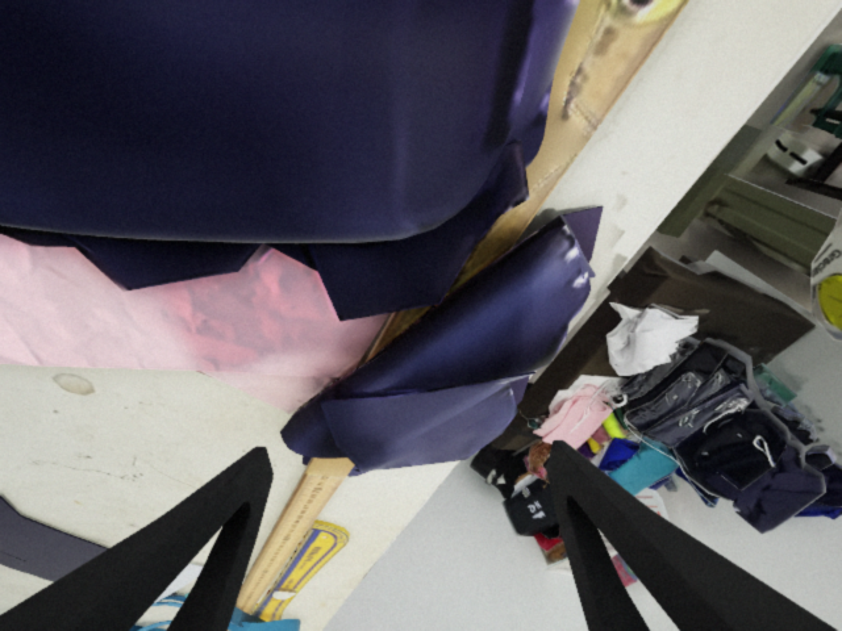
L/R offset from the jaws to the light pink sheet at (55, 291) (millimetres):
138 left
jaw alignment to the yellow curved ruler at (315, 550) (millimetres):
101 left, 270 down
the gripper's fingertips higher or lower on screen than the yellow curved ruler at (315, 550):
higher
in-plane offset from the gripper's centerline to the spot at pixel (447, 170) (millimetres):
11 right, 83 up
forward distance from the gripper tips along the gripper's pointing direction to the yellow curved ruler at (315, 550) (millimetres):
119
